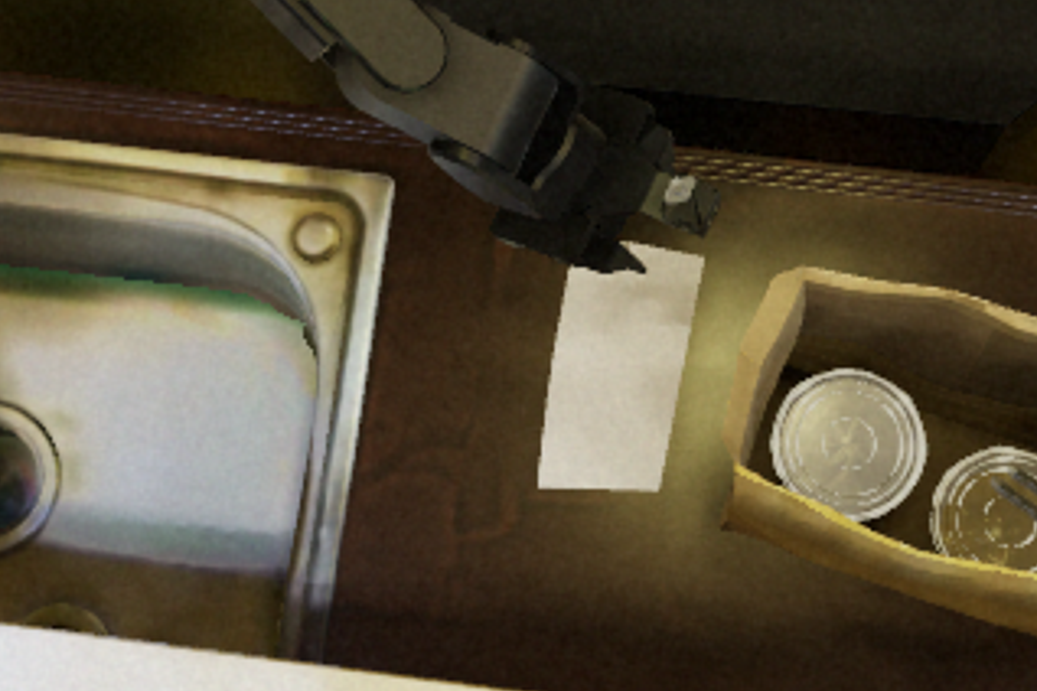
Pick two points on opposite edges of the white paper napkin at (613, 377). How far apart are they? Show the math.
Actual span: about 15.8 cm
Edges: (592, 488), (640, 244)
Span in the image = sqrt((640 - 592)^2 + (488 - 244)^2) = 249 px
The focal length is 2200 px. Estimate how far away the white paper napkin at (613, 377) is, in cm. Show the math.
Depth = focal length * actual span / span in the image = 2200 * 15.8 / 249 = 139.6 cm
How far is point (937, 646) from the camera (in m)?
1.347
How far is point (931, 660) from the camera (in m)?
1.346
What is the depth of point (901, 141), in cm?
205.4
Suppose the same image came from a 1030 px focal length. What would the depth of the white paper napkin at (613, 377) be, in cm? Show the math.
Depth = focal length * actual span / span in the image = 1030 * 15.8 / 249 = 65.4 cm
